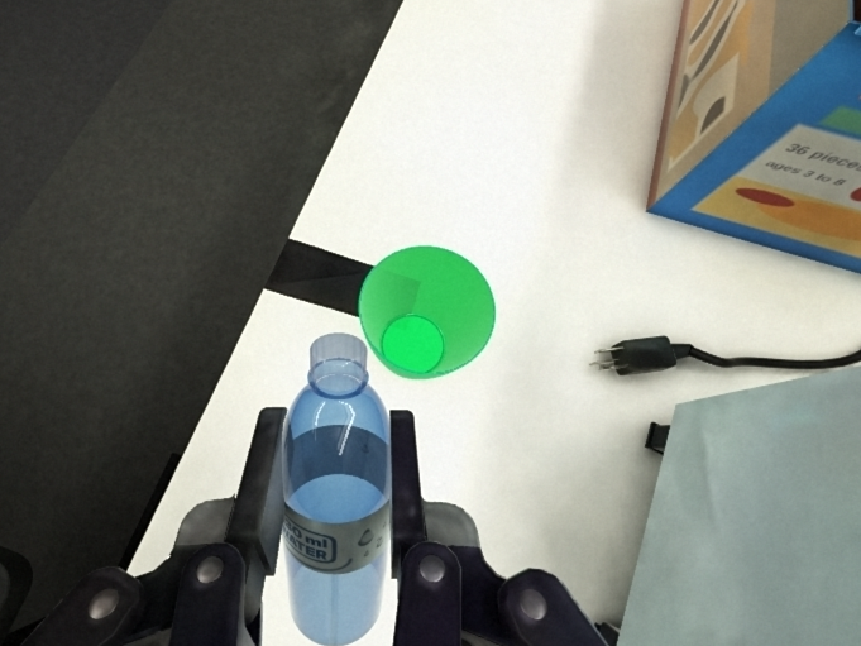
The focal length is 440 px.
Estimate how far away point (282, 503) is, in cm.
11.7
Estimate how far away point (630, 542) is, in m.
0.288
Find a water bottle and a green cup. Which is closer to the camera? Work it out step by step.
Water bottle: at (353, 559), depth: about 12.5 cm
Green cup: at (434, 326), depth: about 32.6 cm
Depths: 12.5 < 32.6
Answer: water bottle
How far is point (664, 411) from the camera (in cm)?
31.4
